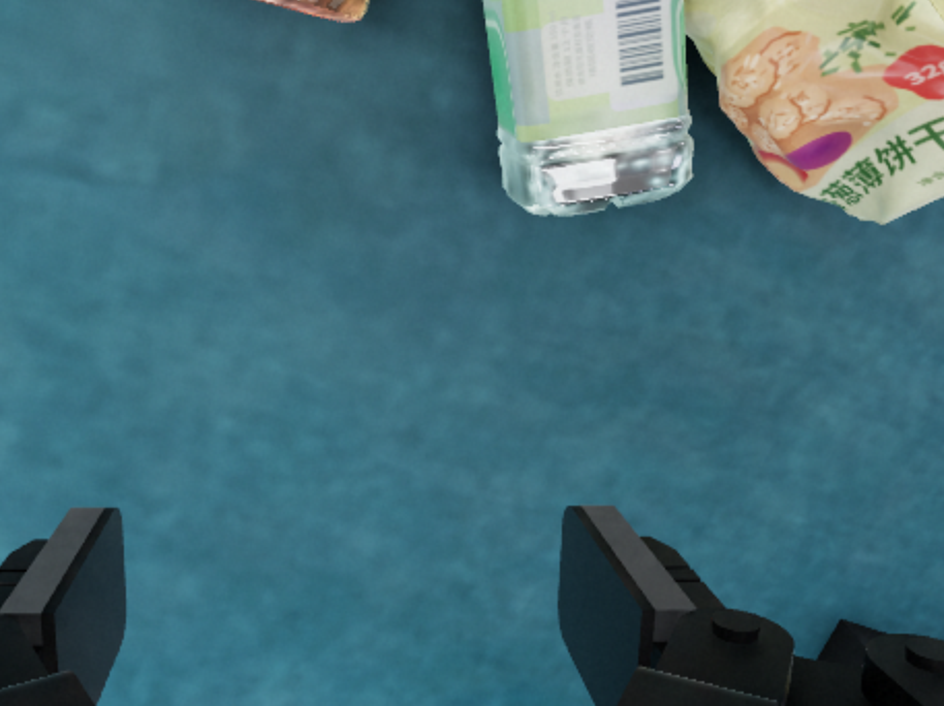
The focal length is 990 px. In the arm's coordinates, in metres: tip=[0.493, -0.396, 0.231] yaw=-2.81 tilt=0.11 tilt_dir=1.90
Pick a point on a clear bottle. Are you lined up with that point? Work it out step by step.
Clear bottle: pixel (608, 9)
Spot straight below the gripper: (332, 253)
Offset right in the image ≈ 0.078 m
Offset up in the image ≈ 0.083 m
Image right, in the arm's axes = (cos(yaw), sin(yaw)) = (cos(-2.81), sin(-2.81)) = (-0.946, -0.326)
Image up, in the arm's axes = (-sin(yaw), cos(yaw)) = (0.326, -0.946)
Move = offset right × image right + offset up × image up = 0.078 × (-0.946, -0.326) + 0.083 × (0.326, -0.946) = (-0.047, -0.104) m
Target = tip + move = (0.493, -0.396) + (-0.047, -0.104) = (0.446, -0.500) m
Distance to move = √((-0.047)² + (-0.104)²) = 0.114 m
Lined up (within 0.02 m)? 0.114 ≥ 0.02, so no
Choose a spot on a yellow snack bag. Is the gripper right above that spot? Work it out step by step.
Yellow snack bag: pixel (823, 15)
Spot straight below the gripper: (332, 253)
Offset right in the image ≈ 0.134 m
Offset up in the image ≈ 0.082 m
Image right, in the arm's axes = (cos(yaw), sin(yaw)) = (cos(-2.81), sin(-2.81)) = (-0.946, -0.326)
Image up, in the arm's axes = (-sin(yaw), cos(yaw)) = (0.326, -0.946)
Move = offset right × image right + offset up × image up = 0.134 × (-0.946, -0.326) + 0.082 × (0.326, -0.946) = (-0.100, -0.121) m
Target = tip + move = (0.493, -0.396) + (-0.100, -0.121) = (0.393, -0.517) m
Distance to move = √((-0.100)² + (-0.121)²) = 0.157 m
Lined up (within 0.02 m)? 0.157 ≥ 0.02, so no
